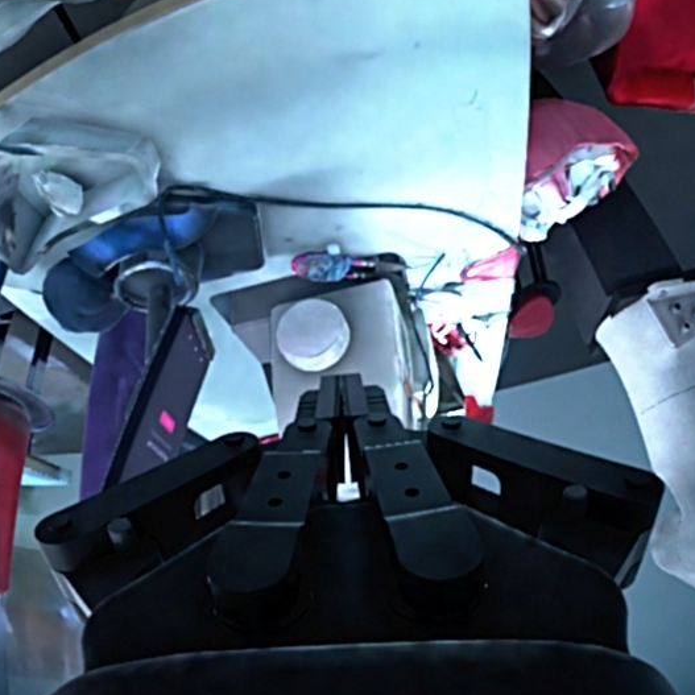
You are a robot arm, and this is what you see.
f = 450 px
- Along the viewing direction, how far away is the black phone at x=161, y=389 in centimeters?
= 26.4
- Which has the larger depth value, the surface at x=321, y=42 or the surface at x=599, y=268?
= surface at x=599, y=268
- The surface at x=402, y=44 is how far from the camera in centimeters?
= 23.1
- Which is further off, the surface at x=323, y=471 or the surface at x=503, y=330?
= surface at x=503, y=330
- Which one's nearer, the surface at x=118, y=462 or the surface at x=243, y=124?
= surface at x=118, y=462
